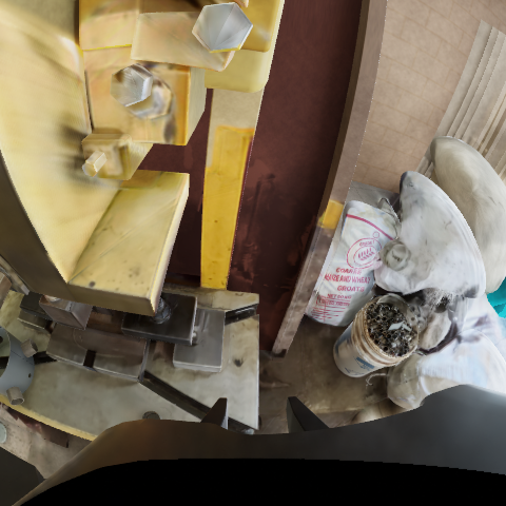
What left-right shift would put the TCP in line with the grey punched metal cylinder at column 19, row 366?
33.9 cm left

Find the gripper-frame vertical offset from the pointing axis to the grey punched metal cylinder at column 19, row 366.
11.5 cm down

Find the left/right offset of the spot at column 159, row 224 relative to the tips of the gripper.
6.2 cm left

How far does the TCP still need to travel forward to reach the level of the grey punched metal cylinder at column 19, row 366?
12.6 cm

